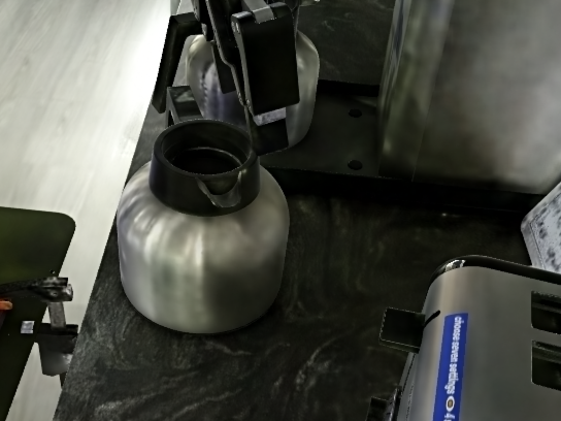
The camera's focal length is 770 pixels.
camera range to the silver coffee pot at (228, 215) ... 26.5 inches
